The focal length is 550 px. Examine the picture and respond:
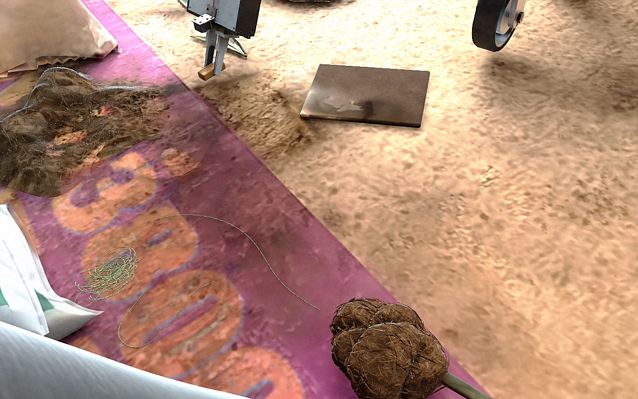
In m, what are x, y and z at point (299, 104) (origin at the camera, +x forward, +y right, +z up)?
(1.109, -0.039, 0.190)

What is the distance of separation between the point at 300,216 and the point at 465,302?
29.7 cm

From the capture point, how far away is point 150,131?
1090 mm

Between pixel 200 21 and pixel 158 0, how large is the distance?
1.744 ft

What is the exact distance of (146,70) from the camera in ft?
4.055

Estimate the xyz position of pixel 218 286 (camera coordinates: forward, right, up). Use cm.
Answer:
(83.9, -15.4, -13.2)

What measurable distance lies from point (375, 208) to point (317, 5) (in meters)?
0.669

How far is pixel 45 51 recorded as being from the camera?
122.7 cm

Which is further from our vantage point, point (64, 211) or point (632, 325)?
point (64, 211)

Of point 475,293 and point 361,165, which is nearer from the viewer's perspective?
point 475,293

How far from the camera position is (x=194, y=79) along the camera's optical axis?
1.200 meters

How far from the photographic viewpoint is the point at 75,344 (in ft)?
2.608

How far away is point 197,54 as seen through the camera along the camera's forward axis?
1263 millimetres

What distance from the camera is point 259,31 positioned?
1.302m

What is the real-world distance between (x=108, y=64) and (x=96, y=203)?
17.19 inches

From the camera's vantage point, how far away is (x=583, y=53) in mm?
1138

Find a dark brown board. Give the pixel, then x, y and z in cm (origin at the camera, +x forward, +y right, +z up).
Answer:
[402,88], at (109.8, 16.6, 22.2)

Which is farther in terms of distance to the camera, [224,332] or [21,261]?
[21,261]
